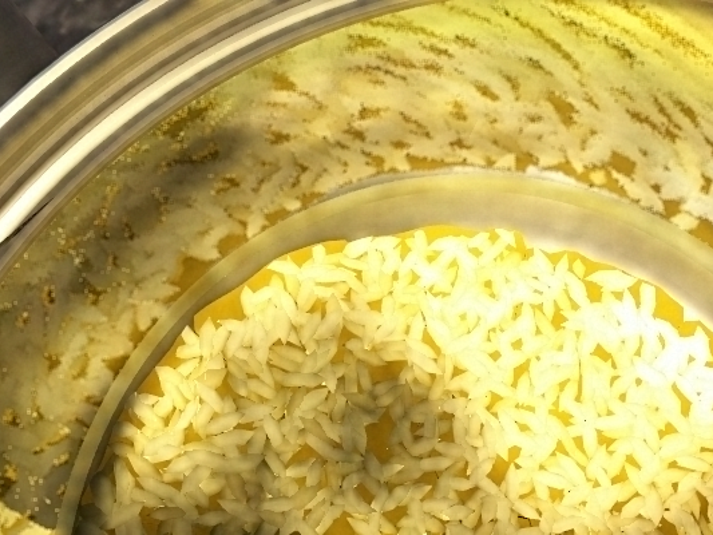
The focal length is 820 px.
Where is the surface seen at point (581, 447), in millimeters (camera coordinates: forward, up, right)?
(168, -37, 46)

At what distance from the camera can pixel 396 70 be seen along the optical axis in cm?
11.7

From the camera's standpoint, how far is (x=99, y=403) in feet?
0.480

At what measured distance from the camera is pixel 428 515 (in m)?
0.159

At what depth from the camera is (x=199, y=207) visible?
4.98 inches

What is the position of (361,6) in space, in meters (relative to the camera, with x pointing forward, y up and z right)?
(0.099, 0.032, 0.001)

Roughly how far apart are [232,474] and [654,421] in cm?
8.6

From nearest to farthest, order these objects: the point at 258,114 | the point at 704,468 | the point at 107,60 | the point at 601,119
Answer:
the point at 107,60, the point at 258,114, the point at 601,119, the point at 704,468

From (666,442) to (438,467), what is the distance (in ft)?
0.155

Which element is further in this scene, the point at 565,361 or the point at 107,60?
the point at 565,361

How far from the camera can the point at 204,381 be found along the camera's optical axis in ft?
0.519

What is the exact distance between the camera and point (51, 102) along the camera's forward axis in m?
0.085

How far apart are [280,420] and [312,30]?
86mm

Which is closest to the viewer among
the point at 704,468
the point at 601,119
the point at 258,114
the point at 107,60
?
the point at 107,60

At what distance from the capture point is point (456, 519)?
15.9 cm

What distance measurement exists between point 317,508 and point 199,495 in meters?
0.022

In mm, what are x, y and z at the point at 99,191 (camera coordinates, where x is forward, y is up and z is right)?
(98, 9, -31)

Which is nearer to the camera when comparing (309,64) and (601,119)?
(309,64)

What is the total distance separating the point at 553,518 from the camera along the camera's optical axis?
0.160 meters

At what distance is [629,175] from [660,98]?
0.028 meters

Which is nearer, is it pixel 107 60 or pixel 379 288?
pixel 107 60

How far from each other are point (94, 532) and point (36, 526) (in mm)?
17

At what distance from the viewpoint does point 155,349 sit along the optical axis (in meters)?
0.157
